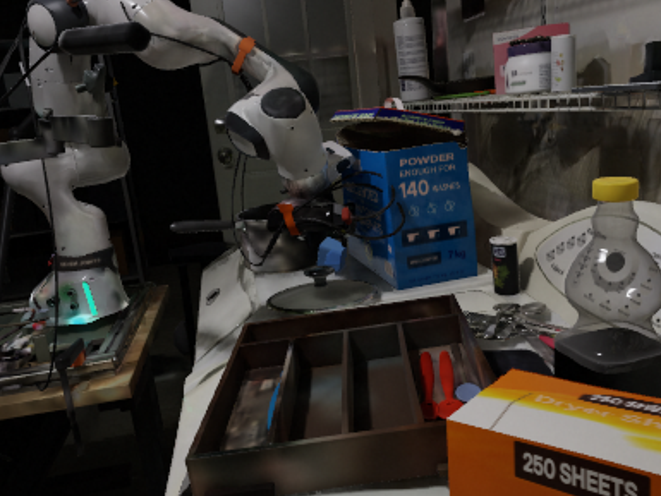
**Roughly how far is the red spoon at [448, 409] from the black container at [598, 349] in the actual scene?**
~6.1 inches

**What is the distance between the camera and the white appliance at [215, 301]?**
49.6 inches, roughly.

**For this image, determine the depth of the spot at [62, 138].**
Looks like 33.4 inches.

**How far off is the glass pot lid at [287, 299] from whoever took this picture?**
The glass pot lid at [287, 299] sits about 39.2 inches away.

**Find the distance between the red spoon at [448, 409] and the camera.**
Depth: 23.3 inches.

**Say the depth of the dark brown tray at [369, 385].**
About 27.0 inches from the camera.

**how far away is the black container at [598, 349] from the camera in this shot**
The depth is 20.5 inches.

